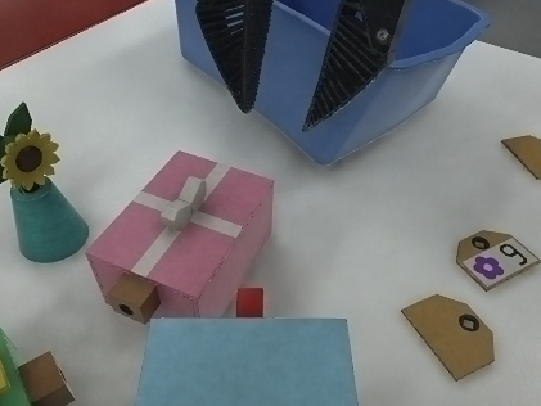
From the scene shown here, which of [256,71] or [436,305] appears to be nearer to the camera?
[256,71]

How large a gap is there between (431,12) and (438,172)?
169mm

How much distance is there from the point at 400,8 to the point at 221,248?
0.503 feet

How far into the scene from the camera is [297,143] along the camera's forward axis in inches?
16.47

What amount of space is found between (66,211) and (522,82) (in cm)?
47.3

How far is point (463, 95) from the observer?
500mm

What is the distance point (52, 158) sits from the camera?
29.6cm

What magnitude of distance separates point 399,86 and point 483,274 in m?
0.151

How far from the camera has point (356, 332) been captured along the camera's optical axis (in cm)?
29.8

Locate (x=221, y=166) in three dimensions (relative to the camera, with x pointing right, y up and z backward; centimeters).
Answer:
(-3.4, 2.5, -32.7)

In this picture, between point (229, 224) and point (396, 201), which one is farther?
point (396, 201)

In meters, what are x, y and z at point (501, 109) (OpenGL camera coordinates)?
(0.230, 0.092, -0.483)

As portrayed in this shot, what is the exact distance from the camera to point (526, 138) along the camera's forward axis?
445 mm

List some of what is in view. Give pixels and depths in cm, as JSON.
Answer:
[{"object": "sunflower", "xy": [12, 149], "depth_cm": 27.0}, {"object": "purple flower tag", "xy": [518, 258], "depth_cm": 34.1}, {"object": "vase", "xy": [49, 233], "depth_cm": 31.9}, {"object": "pink box", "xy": [159, 239], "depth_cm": 27.8}, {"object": "brown tag", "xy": [425, 319], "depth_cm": 30.3}]

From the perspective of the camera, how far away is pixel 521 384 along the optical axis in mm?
276

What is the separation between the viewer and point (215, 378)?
17.0 centimetres

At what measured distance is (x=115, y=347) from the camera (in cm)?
28.5

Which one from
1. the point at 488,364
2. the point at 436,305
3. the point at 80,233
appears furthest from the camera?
the point at 80,233
